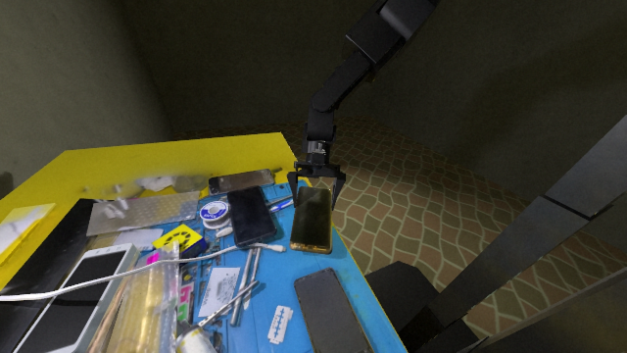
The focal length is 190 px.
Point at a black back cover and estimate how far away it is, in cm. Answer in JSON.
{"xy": [329, 319], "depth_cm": 27.9}
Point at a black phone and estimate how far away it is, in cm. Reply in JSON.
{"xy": [245, 226], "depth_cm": 38.7}
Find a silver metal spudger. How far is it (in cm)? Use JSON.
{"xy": [231, 305], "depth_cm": 28.7}
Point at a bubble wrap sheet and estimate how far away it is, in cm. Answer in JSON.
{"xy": [116, 220], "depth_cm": 38.9}
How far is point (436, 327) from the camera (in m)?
0.432
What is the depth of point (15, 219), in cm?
38.7
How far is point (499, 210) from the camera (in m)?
1.629
